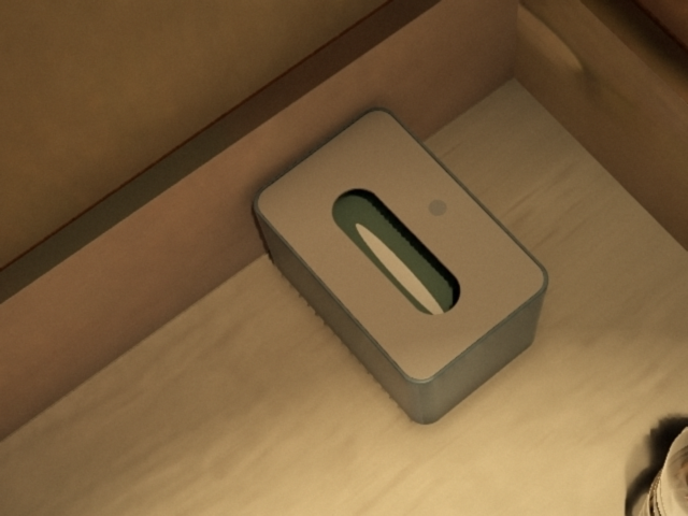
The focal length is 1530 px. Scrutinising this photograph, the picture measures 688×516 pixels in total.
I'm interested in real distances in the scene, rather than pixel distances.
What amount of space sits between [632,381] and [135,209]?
32.6cm

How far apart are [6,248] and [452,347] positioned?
253 mm

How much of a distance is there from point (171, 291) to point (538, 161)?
25.8 cm

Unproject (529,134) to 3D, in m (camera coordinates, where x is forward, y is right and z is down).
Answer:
(1.027, 0.124, -0.082)

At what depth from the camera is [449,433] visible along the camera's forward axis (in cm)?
94.3

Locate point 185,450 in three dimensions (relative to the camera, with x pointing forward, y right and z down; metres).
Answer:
(0.950, -0.098, 0.120)

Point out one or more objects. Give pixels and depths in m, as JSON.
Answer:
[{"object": "blue grey tissue box", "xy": [510, 340], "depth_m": 0.910}]

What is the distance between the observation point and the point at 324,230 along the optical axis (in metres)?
0.906

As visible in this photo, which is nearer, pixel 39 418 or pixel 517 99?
pixel 39 418

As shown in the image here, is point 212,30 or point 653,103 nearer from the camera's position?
point 212,30

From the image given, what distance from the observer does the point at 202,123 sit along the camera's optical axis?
2.846 feet

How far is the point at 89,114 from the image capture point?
788 millimetres

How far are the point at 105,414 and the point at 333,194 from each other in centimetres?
20.4

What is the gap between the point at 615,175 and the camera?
100.5 cm

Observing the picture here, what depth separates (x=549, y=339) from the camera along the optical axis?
0.965m

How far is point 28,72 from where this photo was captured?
0.728 metres

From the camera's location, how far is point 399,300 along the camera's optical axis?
0.884 m

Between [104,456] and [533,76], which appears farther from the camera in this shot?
[533,76]
